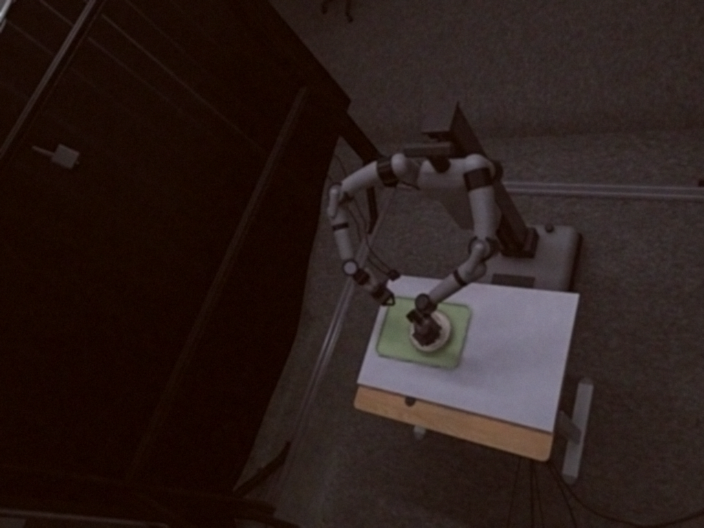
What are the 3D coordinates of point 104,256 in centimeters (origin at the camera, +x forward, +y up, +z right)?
(233.8, 3.0, -103.0)

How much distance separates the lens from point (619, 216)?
8.906 feet

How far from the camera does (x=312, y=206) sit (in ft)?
11.96

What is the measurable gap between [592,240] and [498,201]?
739 mm

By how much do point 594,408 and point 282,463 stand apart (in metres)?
1.61

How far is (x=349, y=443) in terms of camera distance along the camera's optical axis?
293.5 cm

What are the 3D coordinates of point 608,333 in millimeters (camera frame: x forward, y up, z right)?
(2517, -309, 1146)

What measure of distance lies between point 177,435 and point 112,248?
0.97 metres

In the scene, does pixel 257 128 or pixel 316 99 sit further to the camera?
pixel 257 128

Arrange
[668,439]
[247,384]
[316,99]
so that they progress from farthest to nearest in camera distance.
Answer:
[247,384] → [316,99] → [668,439]

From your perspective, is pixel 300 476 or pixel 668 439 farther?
pixel 300 476

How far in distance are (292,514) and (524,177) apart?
2181 mm

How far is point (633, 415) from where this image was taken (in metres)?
2.33

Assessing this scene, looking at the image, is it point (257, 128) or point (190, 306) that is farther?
point (257, 128)

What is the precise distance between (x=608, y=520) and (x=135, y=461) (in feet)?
6.26

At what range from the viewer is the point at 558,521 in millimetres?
2308

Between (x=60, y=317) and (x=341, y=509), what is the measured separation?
160.3 cm

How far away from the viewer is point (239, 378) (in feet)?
9.79

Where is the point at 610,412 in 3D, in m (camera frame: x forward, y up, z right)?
(2.378, -0.629, 1.094)

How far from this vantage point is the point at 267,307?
3.11m

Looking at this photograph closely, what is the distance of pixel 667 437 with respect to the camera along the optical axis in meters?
2.24

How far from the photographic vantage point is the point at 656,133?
279.7 cm

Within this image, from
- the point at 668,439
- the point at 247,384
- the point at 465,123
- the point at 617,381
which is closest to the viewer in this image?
the point at 465,123
